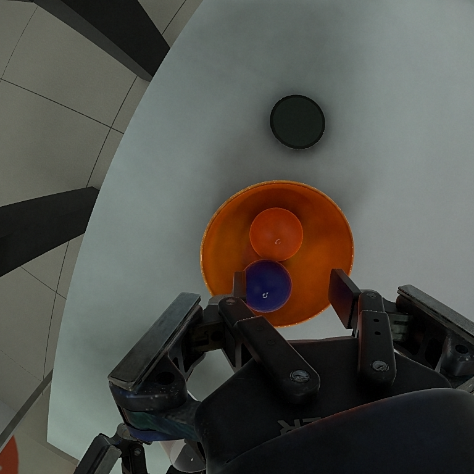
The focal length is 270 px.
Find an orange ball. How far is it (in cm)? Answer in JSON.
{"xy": [276, 239], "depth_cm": 19.6}
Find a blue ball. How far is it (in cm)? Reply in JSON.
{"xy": [278, 281], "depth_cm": 19.5}
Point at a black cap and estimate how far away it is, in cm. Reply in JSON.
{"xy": [289, 117], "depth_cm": 20.5}
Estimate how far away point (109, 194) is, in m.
0.240
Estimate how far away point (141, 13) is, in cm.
45.3
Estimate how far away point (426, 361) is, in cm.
9.2
